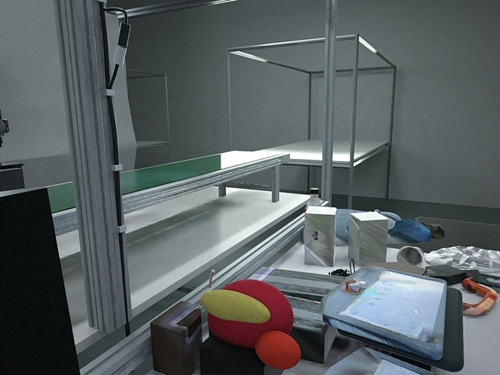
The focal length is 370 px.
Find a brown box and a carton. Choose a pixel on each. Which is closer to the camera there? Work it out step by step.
Brown box: pixel (168, 338), depth ≈ 66.9 cm
Carton: pixel (368, 246), depth ≈ 115.4 cm
Comparison: 66.9 < 115.4
Closer: brown box
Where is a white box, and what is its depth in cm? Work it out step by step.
Pixel: (319, 236)
Opposite edges: (319, 265), (321, 206)
Size in pixels = sqrt((321 - 319)^2 + (265 - 206)^2) = 59 px
Real size ≈ 18.8 cm
Depth = focal length * real size / size in pixels = 370 * 18.8 / 59 = 117.9 cm
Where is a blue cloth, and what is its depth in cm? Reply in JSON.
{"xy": [411, 232], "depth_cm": 135.8}
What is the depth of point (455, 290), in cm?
80.3
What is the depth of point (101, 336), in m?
0.683
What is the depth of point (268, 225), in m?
1.315
